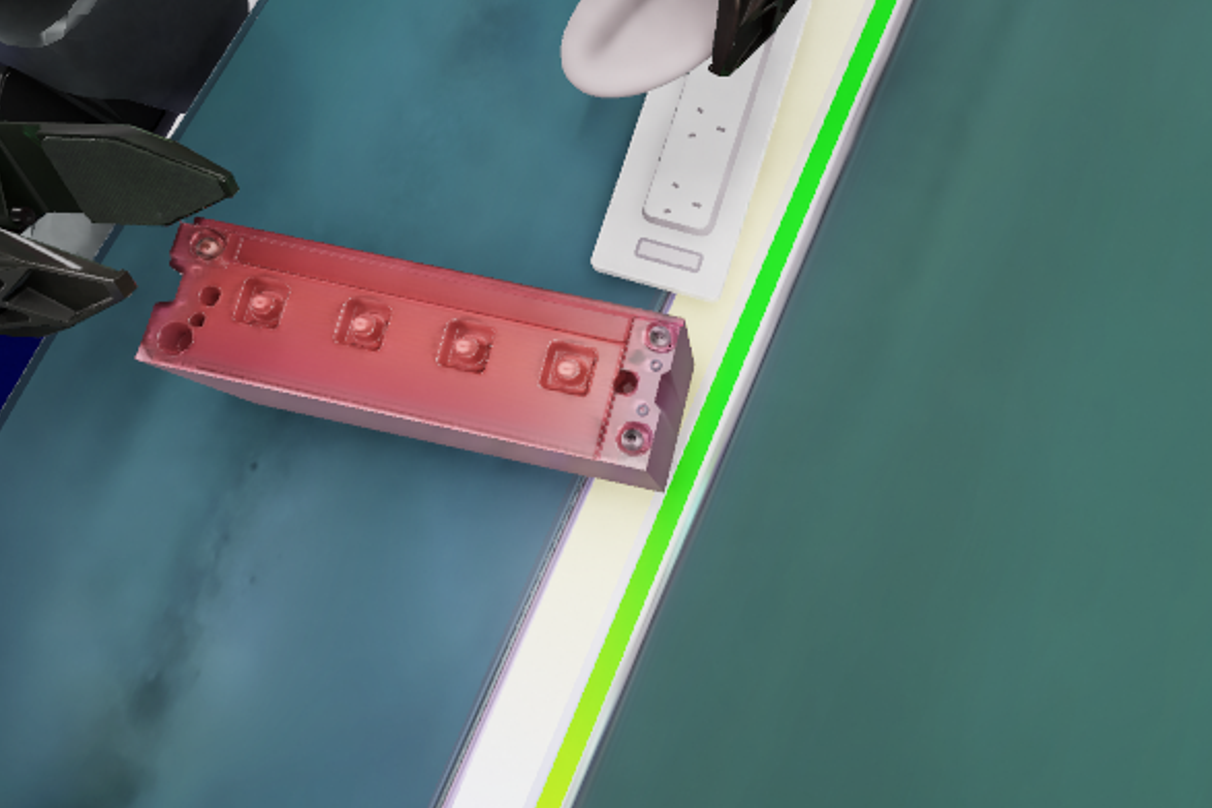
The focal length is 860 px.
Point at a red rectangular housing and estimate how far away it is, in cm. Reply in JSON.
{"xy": [403, 362], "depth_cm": 28.6}
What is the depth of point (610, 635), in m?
0.336
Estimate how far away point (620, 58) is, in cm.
25.6
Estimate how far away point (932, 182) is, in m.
0.369
